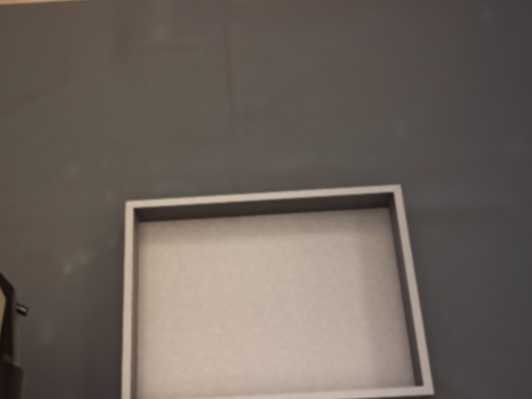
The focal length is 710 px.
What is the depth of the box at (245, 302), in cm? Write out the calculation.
Physical span ≈ 28.1 cm
Edge pixels: (123, 309), (418, 293)
Span in pixels = √((418 - 123)² + (309 - 293)²) = 295 px
Distance from the camera = focal length × physical span / span in pixels = 710 × 28.1 / 295 = 67.6 cm
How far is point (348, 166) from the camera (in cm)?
77.7
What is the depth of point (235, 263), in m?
0.731
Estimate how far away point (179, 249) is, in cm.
74.1
